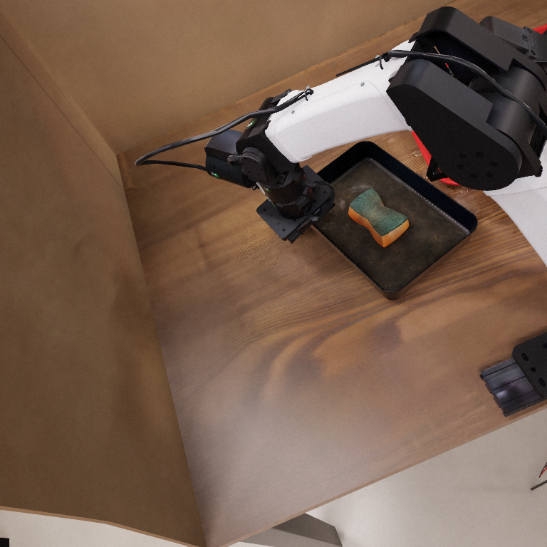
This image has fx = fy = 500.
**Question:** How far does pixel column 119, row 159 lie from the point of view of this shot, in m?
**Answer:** 1.087 meters

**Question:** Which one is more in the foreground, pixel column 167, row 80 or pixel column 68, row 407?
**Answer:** Pixel column 68, row 407

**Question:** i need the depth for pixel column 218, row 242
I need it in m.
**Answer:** 0.899 meters

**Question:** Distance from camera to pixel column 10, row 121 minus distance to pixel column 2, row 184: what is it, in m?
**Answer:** 0.092 meters

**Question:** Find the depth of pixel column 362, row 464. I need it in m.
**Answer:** 0.651 meters

